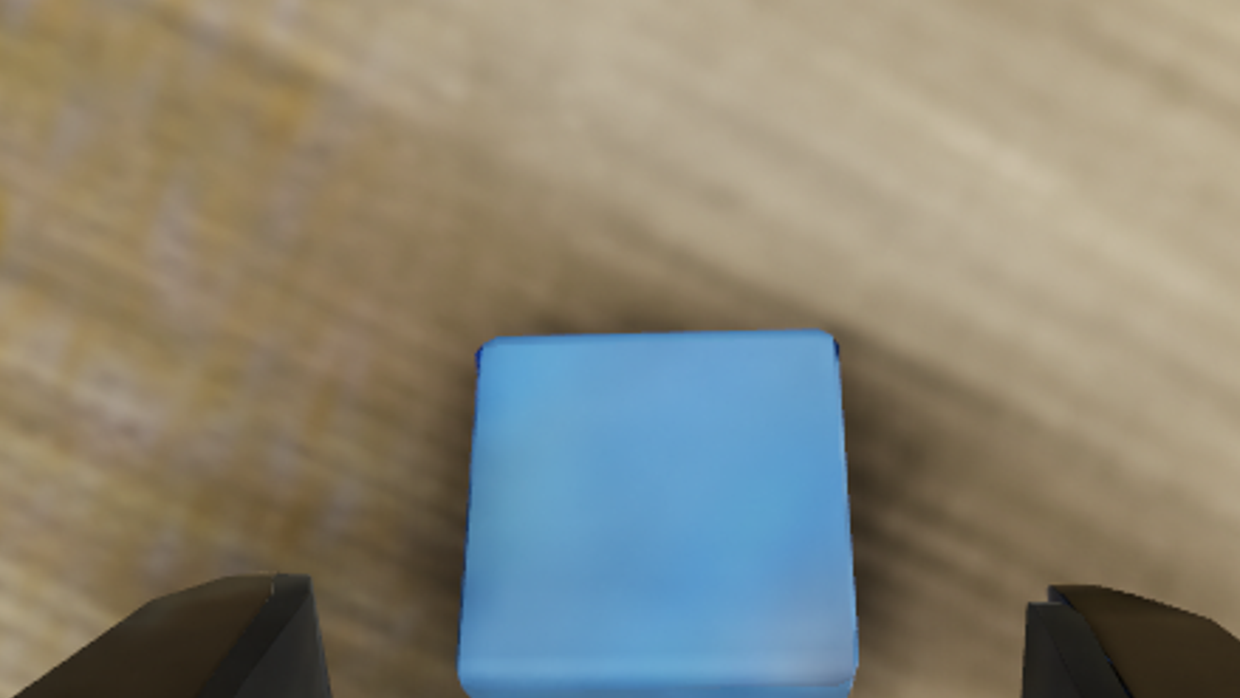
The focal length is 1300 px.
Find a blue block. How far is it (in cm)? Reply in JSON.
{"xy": [665, 566], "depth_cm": 9.8}
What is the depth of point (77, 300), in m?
0.11
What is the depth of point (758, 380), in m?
0.11
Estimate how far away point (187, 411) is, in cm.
11.2
